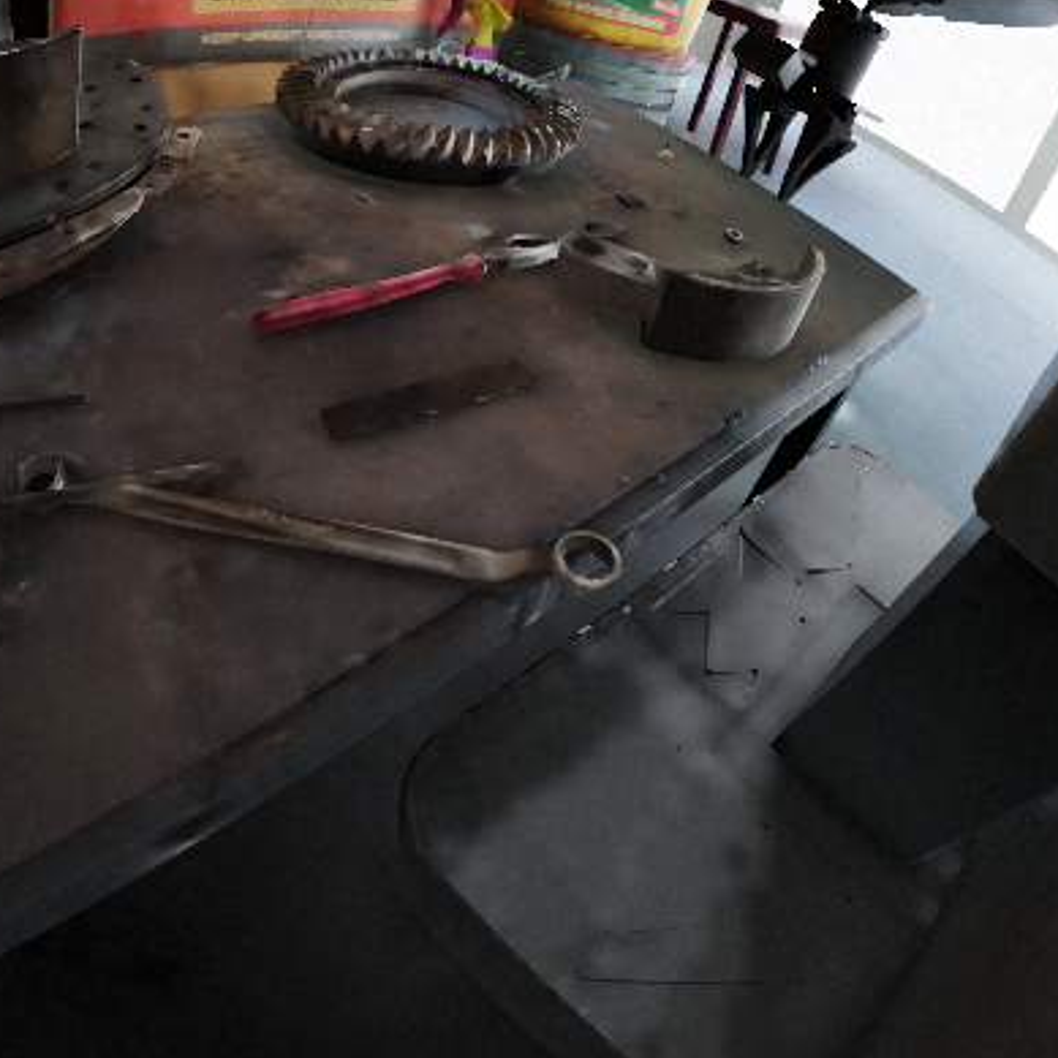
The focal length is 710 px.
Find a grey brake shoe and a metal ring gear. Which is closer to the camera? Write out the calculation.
Grey brake shoe: at (724, 308), depth: about 41.0 cm
Metal ring gear: at (485, 156), depth: about 50.0 cm
Comparison: 41.0 < 50.0
Closer: grey brake shoe
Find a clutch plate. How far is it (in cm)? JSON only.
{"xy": [126, 104], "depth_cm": 35.7}
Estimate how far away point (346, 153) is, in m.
0.485
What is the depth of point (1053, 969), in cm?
19.1
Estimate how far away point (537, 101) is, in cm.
62.2
